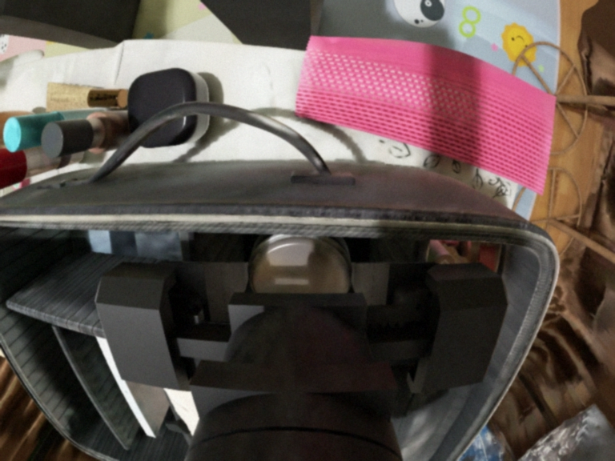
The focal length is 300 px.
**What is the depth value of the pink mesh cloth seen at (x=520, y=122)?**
Roughly 24.1 cm

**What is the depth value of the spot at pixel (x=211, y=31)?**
Roughly 56.5 cm

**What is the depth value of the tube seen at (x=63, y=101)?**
Roughly 23.6 cm

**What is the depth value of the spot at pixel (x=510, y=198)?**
Roughly 28.5 cm

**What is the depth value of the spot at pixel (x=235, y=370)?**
Roughly 6.7 cm

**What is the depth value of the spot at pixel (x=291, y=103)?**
Roughly 25.9 cm

